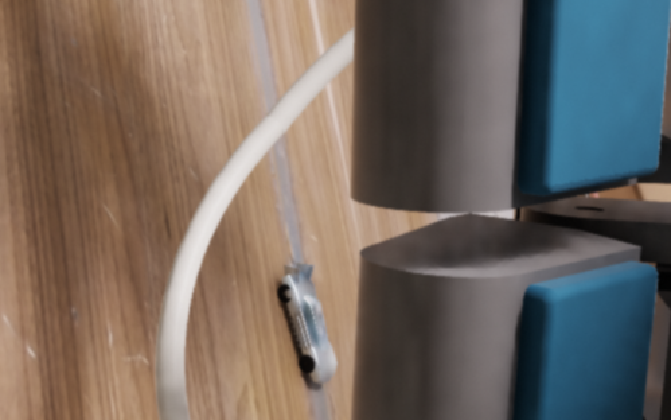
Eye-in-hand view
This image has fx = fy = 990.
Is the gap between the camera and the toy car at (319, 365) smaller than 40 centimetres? no
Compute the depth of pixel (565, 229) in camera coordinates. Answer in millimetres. That's 100 millimetres.
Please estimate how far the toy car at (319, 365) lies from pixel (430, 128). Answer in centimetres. approx 53.1 centimetres
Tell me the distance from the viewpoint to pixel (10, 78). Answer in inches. 17.6 inches from the camera.
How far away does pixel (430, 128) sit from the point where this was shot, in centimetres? About 7.4 centimetres.
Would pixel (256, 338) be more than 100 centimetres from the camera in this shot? no
